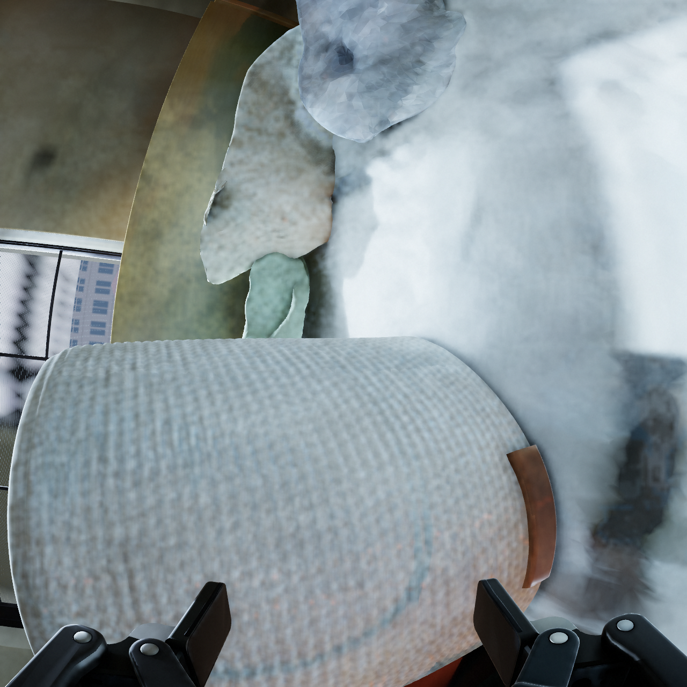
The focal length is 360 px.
Query: How far is the fingertip position from the spot at pixel (605, 178)?
(1) 736 millimeters
(2) 154 millimeters
(3) 71 millimeters
(4) 337 millimeters
Result: 4
Query: In this image, how far are the gripper's fingertips from the spot at pixel (109, 464)?
(1) 124 millimeters
(2) 174 millimeters
Result: 1
Query: Is the closest approach of the TCP's axis to the spot at pixel (286, 375) within 41 millimeters?
(1) Yes
(2) No
Result: 2
Query: Along the approach vector, what's the offset from the TCP to the spot at pixel (286, 375)?
(1) 117 millimeters
(2) 256 millimeters
Result: 1
